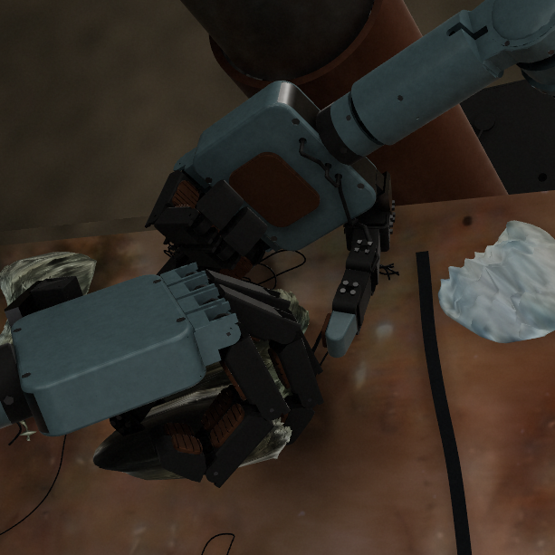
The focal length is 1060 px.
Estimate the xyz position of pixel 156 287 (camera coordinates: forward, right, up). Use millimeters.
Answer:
(611, -69, -6)

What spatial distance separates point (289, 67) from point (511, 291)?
24.9cm

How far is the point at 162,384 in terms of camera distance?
54.4cm

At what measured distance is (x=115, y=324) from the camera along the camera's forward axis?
57.5 centimetres

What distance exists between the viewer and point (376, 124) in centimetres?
68.5

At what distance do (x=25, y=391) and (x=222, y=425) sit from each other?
0.11 m

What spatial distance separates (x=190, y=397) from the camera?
0.66 m

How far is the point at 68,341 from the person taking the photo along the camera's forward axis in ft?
1.87

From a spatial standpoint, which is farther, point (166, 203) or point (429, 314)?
point (429, 314)

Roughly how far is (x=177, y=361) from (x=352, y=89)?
0.807 ft

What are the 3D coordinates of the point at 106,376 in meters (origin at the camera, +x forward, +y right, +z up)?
(0.534, -0.085, -0.049)

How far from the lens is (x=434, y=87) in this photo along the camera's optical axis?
66.0 centimetres

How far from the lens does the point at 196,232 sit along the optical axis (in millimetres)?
700

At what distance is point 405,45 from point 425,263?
0.20 m

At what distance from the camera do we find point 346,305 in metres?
0.71

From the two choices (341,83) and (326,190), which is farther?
(341,83)

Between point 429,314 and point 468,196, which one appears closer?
point 429,314
